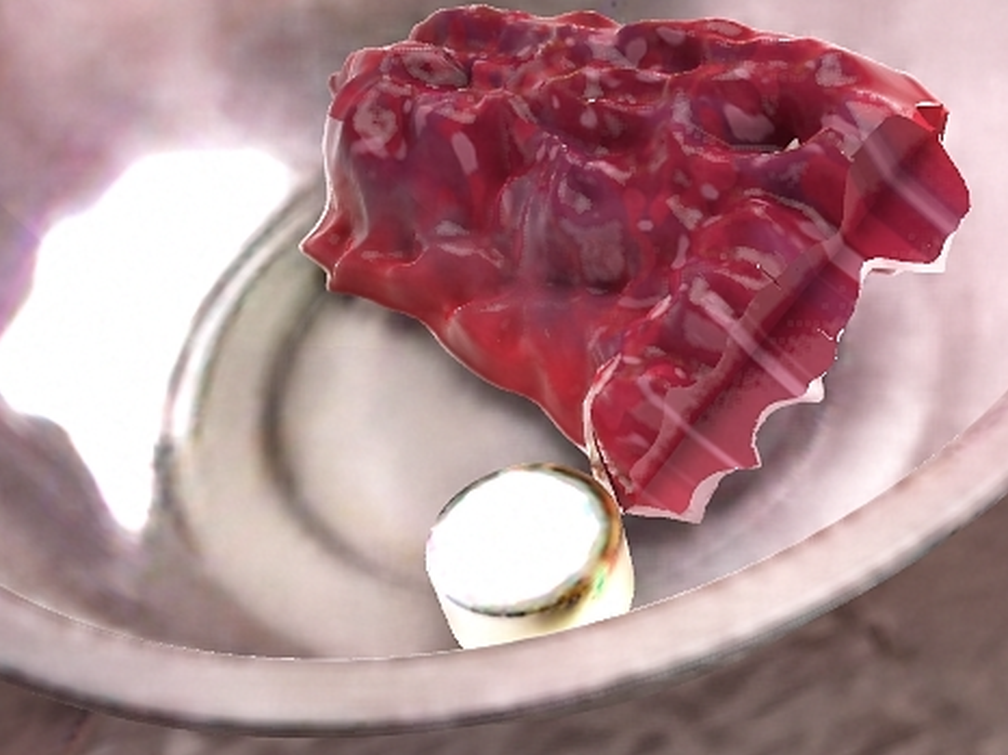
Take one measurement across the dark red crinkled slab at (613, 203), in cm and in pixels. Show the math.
True size ≈ 11.3 cm
Edges: (480, 378), (748, 26)
Size in the image = sqrt((748 - 480)^2 + (378 - 26)^2) = 442 px
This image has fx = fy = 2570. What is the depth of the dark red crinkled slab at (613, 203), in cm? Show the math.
Distance = focal length * true size / size in the image = 2570 * 11.3 / 442 = 65.7 cm
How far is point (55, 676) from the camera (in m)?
0.50
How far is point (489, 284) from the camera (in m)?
0.66
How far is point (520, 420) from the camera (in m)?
0.66
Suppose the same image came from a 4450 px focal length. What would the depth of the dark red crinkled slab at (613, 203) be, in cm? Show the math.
Distance = focal length * true size / size in the image = 4450 * 11.3 / 442 = 113.8 cm
